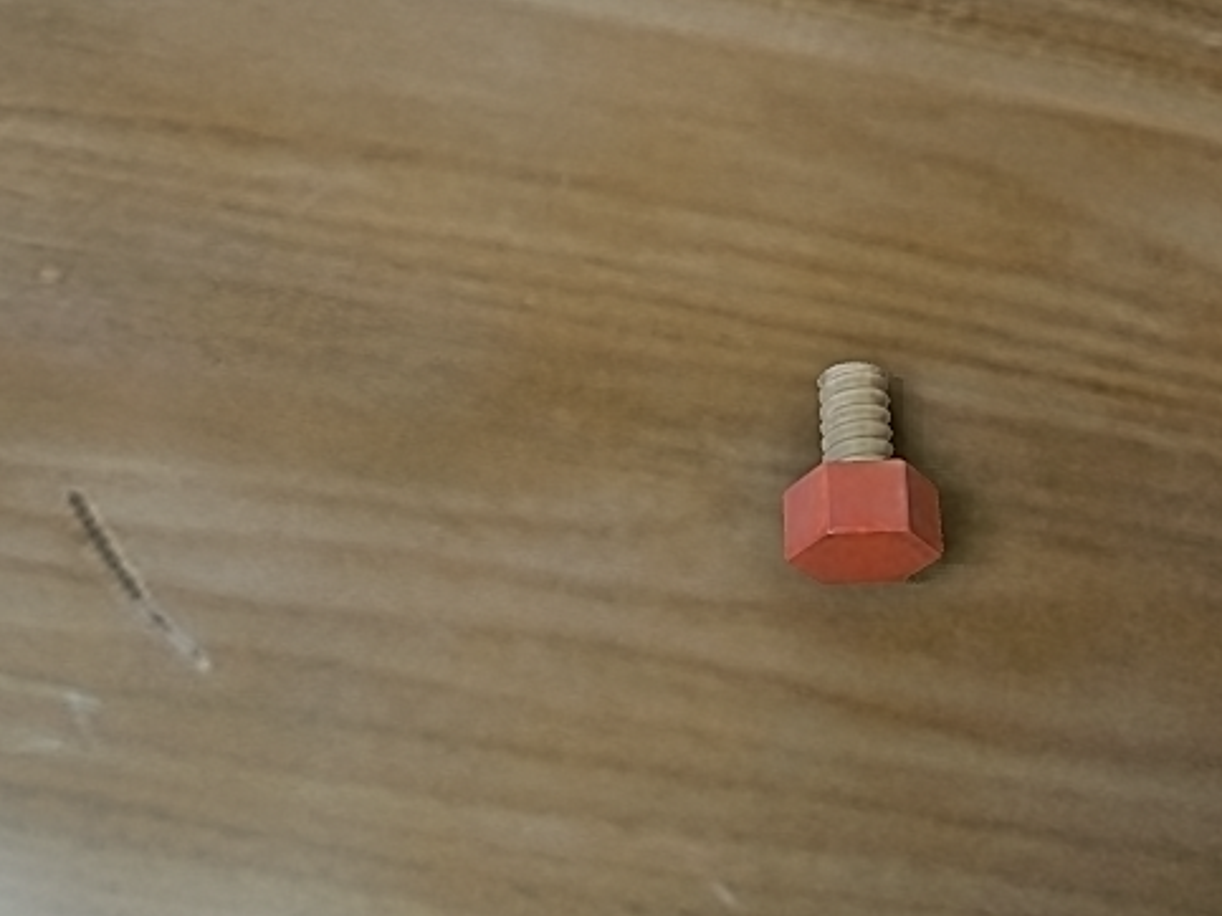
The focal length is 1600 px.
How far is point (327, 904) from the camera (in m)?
0.244
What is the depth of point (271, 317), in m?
0.275
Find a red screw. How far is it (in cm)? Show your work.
Location: (828, 540)
Edges: (864, 362), (864, 584)
Size in pixels = 584 - 362 = 222 px
True size: about 3.6 cm
Distance from the camera = focal length * true size / size in pixels = 1600 * 3.6 / 222 = 25.9 cm
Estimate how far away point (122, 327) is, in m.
0.273
